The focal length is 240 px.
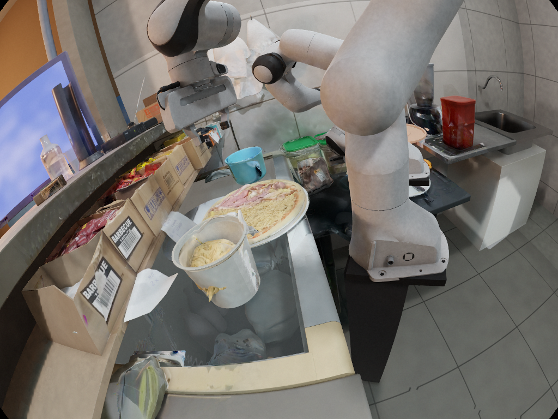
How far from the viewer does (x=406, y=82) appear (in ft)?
0.684

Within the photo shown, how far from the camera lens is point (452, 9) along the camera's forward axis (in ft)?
0.513

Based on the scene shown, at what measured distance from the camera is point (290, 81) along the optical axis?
0.742 metres

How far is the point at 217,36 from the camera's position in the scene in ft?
1.004

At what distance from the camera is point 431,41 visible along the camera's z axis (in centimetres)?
19.4

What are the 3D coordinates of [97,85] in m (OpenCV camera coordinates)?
(-0.949, -0.646, 0.856)

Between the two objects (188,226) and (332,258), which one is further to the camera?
(332,258)

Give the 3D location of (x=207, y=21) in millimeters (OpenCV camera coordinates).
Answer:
(-107, -282, 263)

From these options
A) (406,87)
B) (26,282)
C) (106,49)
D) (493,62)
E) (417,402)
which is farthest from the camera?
(493,62)

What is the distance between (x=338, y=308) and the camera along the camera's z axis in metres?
1.246

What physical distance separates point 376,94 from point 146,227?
0.494 meters

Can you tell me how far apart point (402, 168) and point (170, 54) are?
400mm

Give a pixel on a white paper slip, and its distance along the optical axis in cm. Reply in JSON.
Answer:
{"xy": [153, 291], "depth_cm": 37.5}

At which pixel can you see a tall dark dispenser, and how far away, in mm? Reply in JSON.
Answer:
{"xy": [73, 130], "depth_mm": 568}

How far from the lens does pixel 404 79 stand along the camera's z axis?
205mm

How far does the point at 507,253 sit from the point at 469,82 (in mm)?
1247

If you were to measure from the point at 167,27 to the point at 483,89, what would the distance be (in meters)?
2.003

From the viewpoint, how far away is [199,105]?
416 mm

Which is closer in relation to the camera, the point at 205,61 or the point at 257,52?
the point at 205,61
